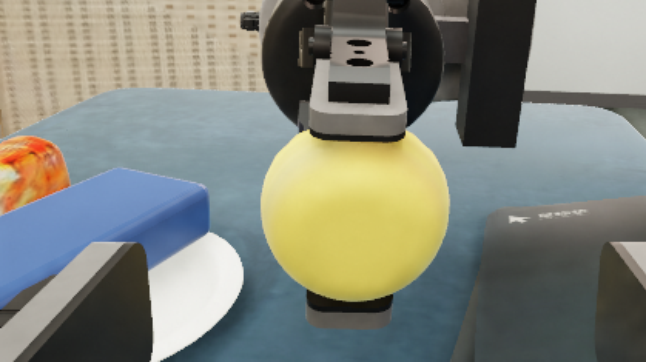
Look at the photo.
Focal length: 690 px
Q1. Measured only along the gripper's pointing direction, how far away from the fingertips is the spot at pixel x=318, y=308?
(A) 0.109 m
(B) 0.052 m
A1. B

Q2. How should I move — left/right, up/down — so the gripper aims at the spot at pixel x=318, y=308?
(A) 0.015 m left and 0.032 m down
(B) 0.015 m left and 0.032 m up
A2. A

